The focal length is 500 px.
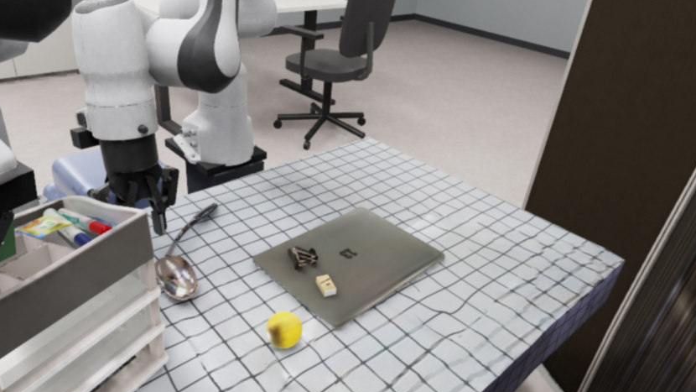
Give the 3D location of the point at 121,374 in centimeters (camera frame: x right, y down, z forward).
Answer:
(-29.9, 23.6, 65.4)

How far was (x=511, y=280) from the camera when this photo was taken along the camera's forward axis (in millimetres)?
933

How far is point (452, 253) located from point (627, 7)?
78.0cm

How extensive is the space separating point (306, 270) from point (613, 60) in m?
0.971

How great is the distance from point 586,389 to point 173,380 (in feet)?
3.996

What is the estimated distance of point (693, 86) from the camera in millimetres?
1087

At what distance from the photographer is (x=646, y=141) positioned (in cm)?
120.8

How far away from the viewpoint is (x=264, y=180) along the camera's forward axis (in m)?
1.168

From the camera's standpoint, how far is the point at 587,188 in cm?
139.7

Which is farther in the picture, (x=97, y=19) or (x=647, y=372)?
(x=647, y=372)

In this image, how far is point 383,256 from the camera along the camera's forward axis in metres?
0.938

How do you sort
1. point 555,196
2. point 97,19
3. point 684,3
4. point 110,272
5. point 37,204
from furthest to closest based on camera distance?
point 555,196 → point 684,3 → point 37,204 → point 97,19 → point 110,272

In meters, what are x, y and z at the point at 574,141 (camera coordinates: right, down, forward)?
(0.637, -0.153, 1.433)

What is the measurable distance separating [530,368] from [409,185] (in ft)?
1.660

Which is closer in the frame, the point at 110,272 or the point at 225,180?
the point at 110,272

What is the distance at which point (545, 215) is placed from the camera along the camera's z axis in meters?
1.570

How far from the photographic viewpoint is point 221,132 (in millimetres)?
1158
